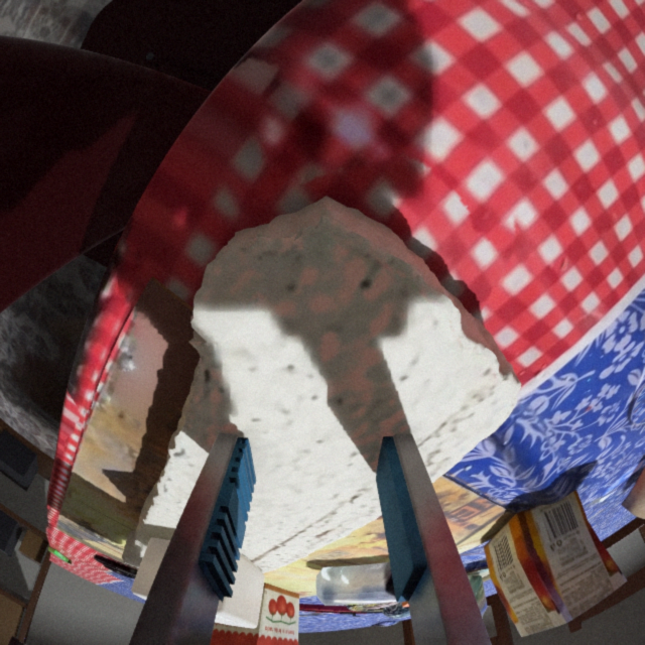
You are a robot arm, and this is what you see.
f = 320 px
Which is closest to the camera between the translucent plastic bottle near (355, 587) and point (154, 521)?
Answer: point (154, 521)
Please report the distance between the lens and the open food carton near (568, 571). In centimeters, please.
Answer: about 13.4 cm
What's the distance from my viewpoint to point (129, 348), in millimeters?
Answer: about 106 mm
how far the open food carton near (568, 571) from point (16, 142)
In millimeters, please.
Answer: about 395 mm
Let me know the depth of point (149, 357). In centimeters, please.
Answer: about 10.8 cm
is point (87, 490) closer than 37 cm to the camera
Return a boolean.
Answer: true
